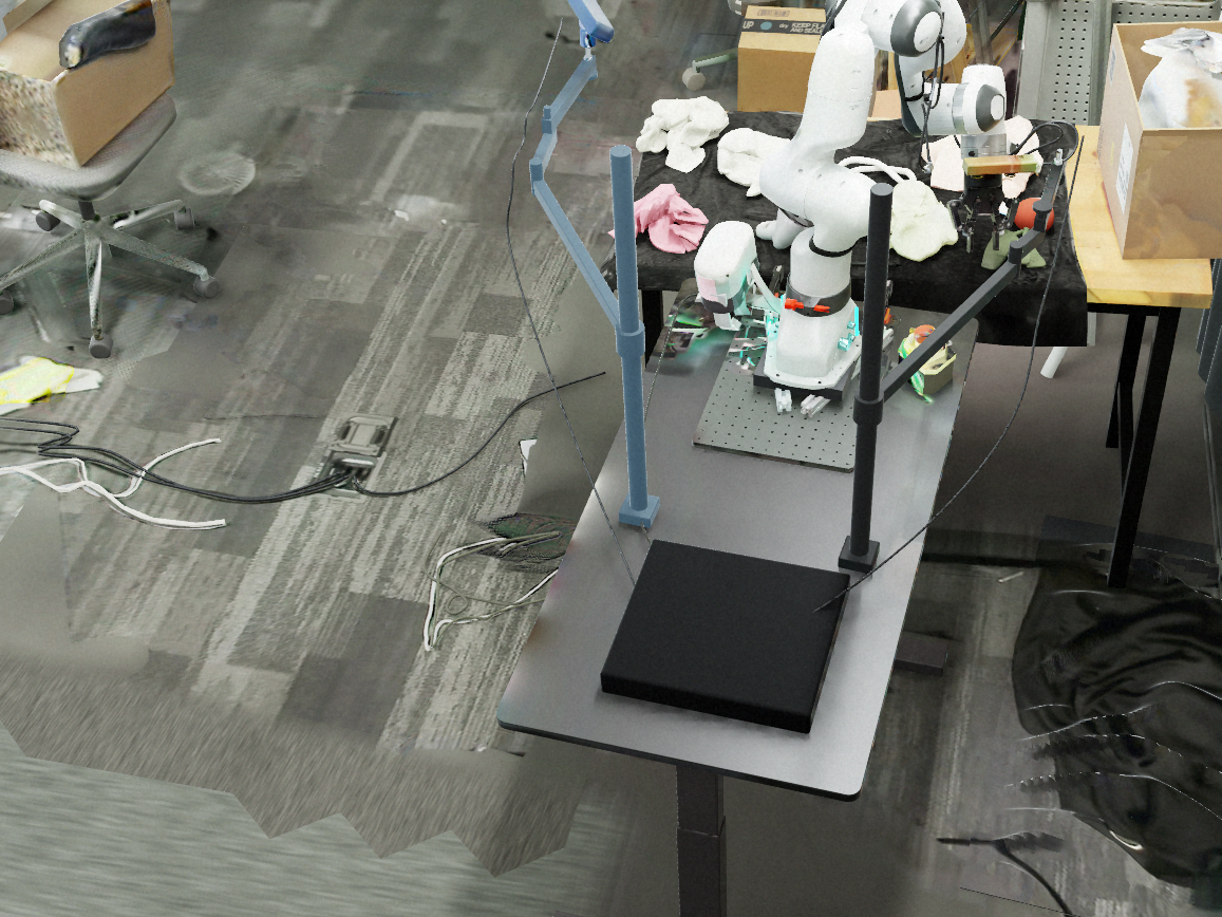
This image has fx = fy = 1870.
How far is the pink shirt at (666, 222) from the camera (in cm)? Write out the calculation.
True size ≈ 11.7 cm
Opposite edges: (655, 245), (680, 196)
Size in the image = sqrt((680 - 655)^2 + (245 - 196)^2) = 55 px
Depth = focal length * true size / size in the image = 1870 * 11.7 / 55 = 397.8 cm
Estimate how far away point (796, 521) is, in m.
3.337
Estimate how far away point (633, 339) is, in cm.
305.6
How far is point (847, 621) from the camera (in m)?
3.160
